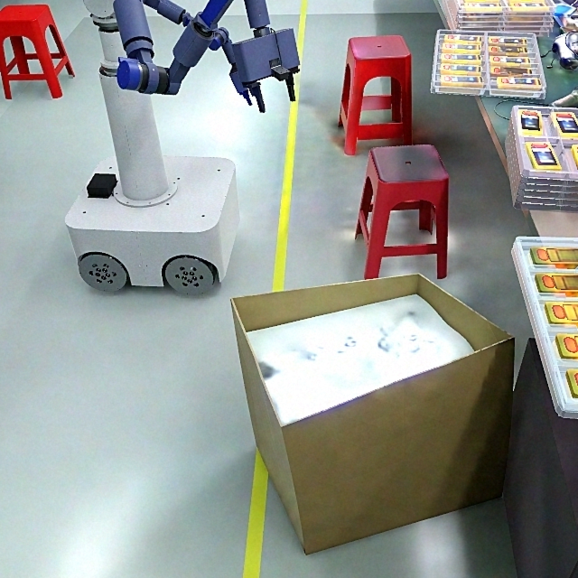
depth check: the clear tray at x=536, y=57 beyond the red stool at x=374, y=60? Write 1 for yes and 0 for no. 0
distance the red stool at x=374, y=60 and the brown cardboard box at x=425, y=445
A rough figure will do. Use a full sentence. The real-world distance between the red stool at x=374, y=60 and the brown cardboard box at x=425, y=445 is approximately 2.1m.
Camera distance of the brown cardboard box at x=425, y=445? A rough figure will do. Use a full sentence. The brown cardboard box at x=425, y=445 is at a depth of 1.6m.
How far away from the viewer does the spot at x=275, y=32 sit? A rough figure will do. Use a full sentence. The depth at the spot at x=275, y=32 is 1.5m.
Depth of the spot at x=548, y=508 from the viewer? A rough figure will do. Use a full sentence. The distance from the camera to the spot at x=548, y=508 is 1.5m.
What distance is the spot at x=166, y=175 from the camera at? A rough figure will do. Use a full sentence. The range from the camera to the spot at x=166, y=175 is 2.6m.
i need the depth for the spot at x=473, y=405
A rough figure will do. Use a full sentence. The spot at x=473, y=405 is at a depth of 1.6m.
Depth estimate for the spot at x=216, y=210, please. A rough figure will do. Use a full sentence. The distance between the lens and the spot at x=216, y=210 is 2.5m.
